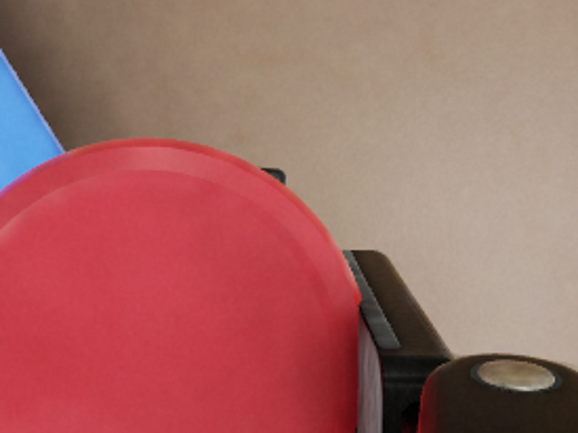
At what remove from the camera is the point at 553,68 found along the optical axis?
239mm

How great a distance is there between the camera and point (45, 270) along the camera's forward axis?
8.1cm

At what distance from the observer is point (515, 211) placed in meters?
0.242

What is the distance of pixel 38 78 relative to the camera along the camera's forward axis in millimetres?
235

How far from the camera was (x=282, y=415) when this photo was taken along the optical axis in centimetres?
8.4

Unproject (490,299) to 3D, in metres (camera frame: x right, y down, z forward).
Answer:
(0.050, 0.020, 0.243)

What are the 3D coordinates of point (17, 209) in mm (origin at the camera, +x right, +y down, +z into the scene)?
(-23, -1, 80)

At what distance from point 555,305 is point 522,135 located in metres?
0.043

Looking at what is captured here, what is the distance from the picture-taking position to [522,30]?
0.781 feet

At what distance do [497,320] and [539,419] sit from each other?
190 millimetres

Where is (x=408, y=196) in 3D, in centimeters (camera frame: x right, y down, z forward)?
(3.0, -0.5, 24.1)

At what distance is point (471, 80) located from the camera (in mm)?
239

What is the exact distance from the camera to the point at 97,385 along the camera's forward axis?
8.3cm

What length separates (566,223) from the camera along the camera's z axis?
0.242 m
